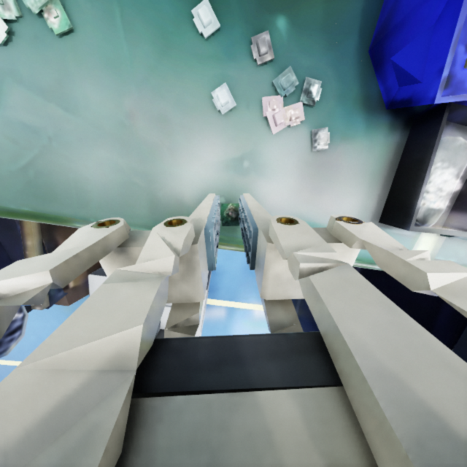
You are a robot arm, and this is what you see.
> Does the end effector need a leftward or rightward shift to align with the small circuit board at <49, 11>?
left
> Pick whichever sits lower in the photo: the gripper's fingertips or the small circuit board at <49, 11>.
the gripper's fingertips
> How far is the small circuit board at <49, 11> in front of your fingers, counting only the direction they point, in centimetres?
5.9 centimetres
